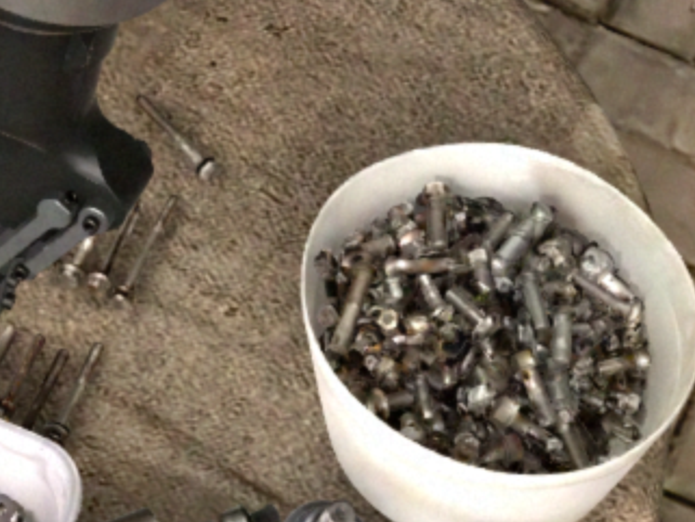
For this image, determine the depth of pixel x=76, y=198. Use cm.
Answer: 64.6 cm.
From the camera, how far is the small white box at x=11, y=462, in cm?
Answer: 79.2 cm.
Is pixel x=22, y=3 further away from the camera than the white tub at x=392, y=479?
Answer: No.
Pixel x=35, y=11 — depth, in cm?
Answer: 57.3 cm.
